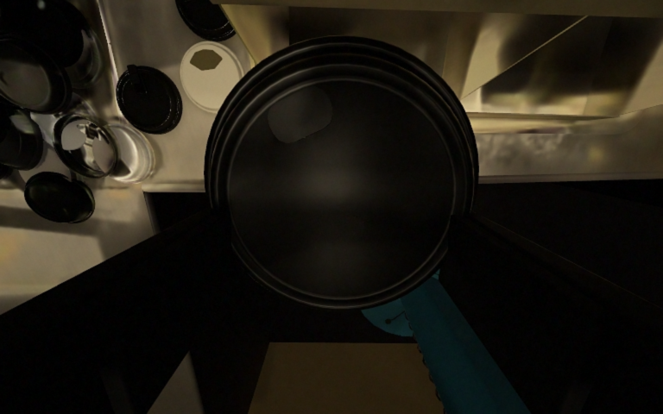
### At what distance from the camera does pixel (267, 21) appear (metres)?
about 0.209 m

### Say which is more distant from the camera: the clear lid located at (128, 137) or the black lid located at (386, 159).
the clear lid

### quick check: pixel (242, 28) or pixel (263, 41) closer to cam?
pixel (242, 28)

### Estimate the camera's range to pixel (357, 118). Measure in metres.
about 0.060 m

